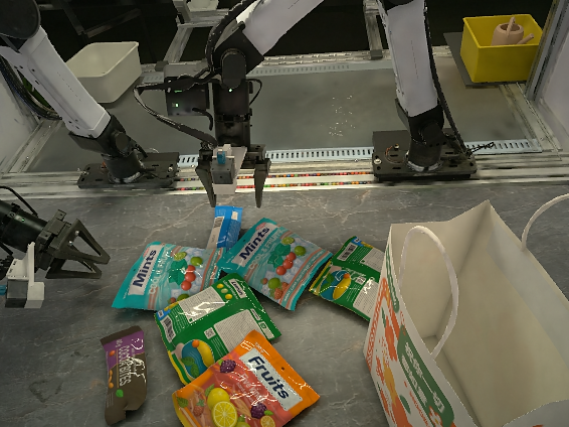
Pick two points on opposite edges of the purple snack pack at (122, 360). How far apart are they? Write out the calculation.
True span ~ 11.9 cm
Edge pixels: (121, 330), (126, 409)
Span in the image = sqrt((126 - 121)**2 + (409 - 330)**2) = 79 px
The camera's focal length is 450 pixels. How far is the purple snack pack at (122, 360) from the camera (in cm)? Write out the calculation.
Depth = focal length * true span / span in the image = 450 * 11.9 / 79 = 67.8 cm
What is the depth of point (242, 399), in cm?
57.9
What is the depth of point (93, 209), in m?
0.894
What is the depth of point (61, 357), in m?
0.676
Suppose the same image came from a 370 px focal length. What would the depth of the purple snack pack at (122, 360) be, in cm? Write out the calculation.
Depth = focal length * true span / span in the image = 370 * 11.9 / 79 = 55.7 cm
